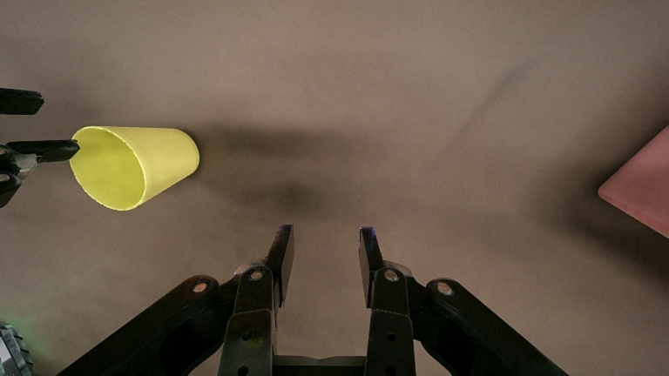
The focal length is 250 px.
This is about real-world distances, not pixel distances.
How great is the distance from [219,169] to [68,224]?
0.925 ft

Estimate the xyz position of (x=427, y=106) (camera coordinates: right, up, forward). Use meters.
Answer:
(0.087, 0.077, 0.233)

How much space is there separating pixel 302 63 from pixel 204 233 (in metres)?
0.25

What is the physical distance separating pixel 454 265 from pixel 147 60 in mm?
405

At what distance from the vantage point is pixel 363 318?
1.085ft

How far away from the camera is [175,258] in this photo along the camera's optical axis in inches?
13.93

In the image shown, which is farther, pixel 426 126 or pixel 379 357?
pixel 426 126

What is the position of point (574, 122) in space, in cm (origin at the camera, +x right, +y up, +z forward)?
(21.1, 5.8, 21.7)

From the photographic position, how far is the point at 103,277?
1.293 ft

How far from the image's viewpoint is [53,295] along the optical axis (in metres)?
0.43

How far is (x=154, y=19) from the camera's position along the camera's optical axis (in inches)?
9.81

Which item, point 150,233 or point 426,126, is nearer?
point 426,126

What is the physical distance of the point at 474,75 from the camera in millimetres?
218

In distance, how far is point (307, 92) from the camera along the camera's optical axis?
0.25 m

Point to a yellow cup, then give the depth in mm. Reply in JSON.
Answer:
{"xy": [166, 159], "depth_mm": 236}

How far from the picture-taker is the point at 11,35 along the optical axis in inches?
11.11

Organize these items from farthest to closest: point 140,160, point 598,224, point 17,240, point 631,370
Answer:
point 17,240, point 631,370, point 598,224, point 140,160

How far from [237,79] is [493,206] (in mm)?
294
